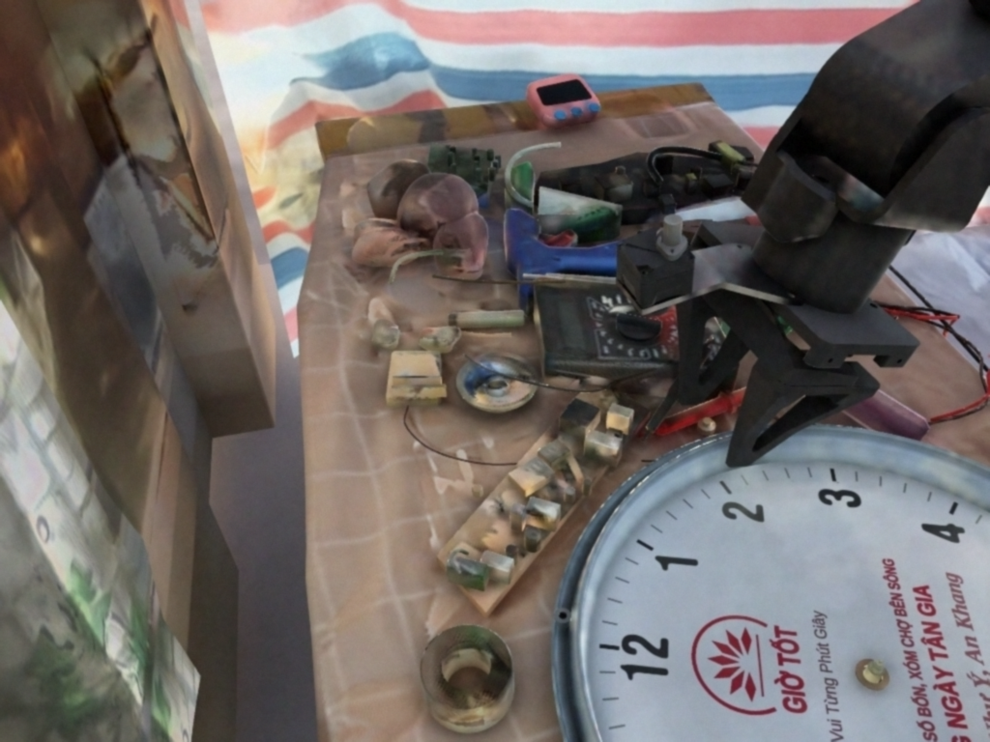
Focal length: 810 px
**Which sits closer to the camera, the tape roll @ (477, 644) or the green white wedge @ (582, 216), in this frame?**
the tape roll

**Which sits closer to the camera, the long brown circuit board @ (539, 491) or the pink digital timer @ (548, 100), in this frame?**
the long brown circuit board

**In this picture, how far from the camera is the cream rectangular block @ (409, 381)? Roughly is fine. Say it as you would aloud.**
twenty inches

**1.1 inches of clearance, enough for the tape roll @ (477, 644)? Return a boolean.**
false

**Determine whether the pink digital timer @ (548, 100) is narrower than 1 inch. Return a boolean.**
false

